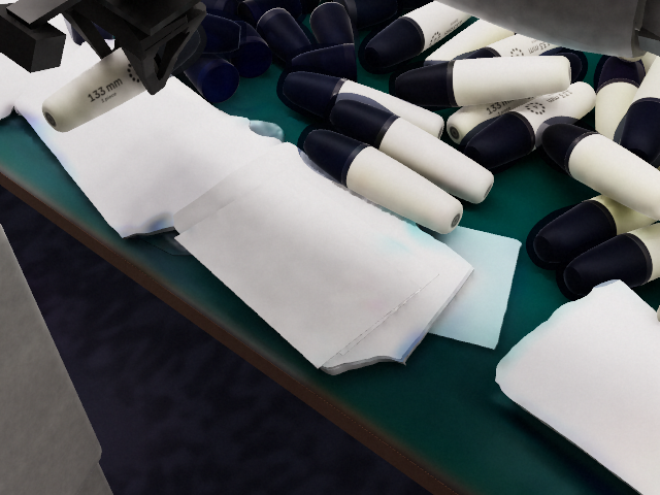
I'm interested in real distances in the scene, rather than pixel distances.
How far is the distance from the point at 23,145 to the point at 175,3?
223 mm

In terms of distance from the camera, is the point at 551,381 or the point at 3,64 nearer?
the point at 551,381

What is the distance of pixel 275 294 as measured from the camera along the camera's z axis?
55.1 centimetres

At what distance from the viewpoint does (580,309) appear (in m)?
0.520

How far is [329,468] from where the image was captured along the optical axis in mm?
1294

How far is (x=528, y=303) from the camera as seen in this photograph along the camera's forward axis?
560 mm

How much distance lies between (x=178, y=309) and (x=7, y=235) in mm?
1190

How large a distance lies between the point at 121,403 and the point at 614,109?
3.281 ft

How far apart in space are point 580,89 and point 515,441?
31.8 cm

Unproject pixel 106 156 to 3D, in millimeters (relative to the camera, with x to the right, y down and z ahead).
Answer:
(-177, -72, 653)

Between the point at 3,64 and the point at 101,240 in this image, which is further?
the point at 3,64

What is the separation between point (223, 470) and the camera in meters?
1.294

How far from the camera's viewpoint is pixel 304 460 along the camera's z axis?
1.304 metres

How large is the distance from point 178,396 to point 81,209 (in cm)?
81.2

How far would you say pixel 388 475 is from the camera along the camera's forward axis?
4.213ft

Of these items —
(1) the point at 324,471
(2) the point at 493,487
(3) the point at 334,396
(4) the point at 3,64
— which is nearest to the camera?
(2) the point at 493,487

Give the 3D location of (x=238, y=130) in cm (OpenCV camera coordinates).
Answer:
(-7.4, -9.5, 67.1)

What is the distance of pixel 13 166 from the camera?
0.661 metres

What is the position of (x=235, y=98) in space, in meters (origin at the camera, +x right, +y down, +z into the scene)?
(-0.082, -0.130, 0.716)

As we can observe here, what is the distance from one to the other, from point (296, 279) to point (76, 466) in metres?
0.186

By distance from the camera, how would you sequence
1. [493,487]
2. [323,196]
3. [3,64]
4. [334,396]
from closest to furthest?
[493,487], [334,396], [323,196], [3,64]

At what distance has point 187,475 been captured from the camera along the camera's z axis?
4.229 feet

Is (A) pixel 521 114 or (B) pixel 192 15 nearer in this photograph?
(B) pixel 192 15
